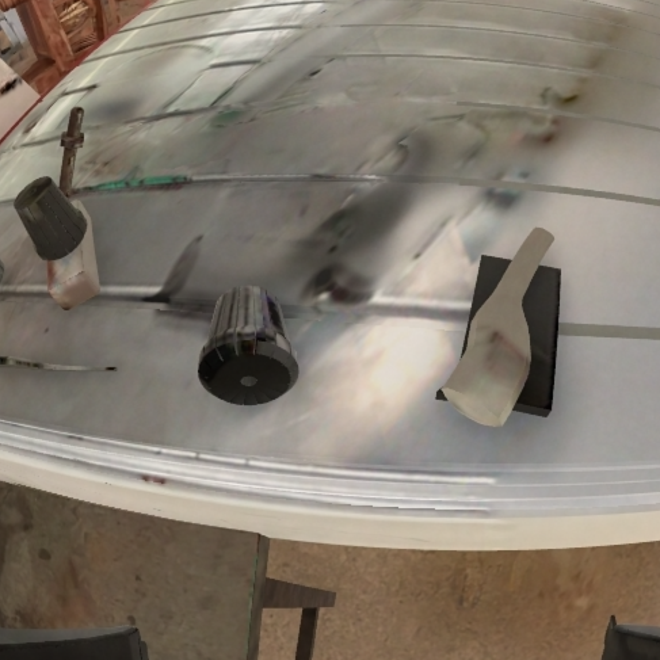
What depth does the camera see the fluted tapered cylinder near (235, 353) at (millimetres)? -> 215 millimetres
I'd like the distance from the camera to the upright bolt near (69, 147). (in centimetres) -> 35.8 centimetres
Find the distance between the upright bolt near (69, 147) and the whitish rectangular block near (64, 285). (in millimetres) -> 154 millimetres
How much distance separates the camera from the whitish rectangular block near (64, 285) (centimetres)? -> 29.4 centimetres
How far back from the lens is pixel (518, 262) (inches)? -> 10.2 inches
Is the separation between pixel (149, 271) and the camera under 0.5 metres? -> yes
